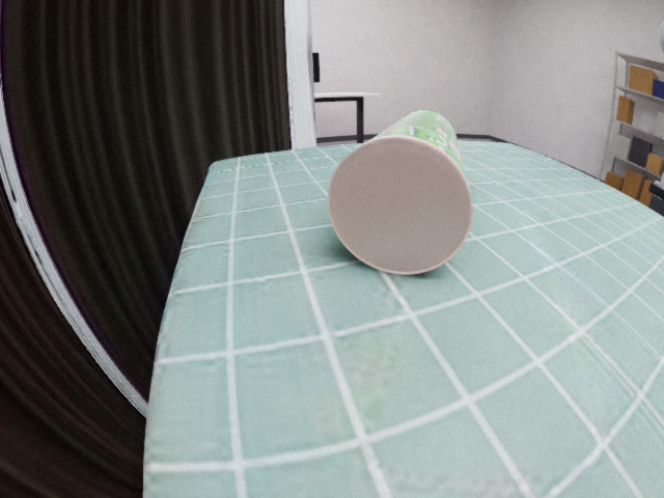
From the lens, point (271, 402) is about 9.0 centimetres away.
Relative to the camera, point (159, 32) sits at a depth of 27.7 centimetres.
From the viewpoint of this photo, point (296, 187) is 26.9 centimetres away.
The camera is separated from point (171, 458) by 6.7 centimetres.
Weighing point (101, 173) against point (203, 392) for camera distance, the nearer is point (203, 392).
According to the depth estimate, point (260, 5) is 34.9 centimetres from the camera.
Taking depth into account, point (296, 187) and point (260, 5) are 35.9 centimetres apart.
